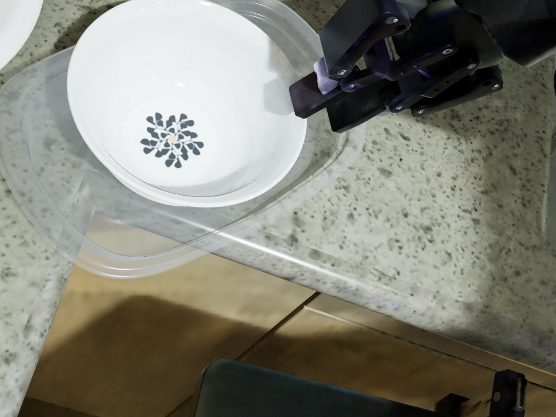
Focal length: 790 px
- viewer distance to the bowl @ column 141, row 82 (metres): 0.530
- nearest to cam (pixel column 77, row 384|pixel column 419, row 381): pixel column 419, row 381
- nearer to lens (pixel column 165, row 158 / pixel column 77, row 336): pixel column 165, row 158
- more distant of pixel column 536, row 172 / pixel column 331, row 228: pixel column 536, row 172
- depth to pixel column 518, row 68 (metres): 0.682
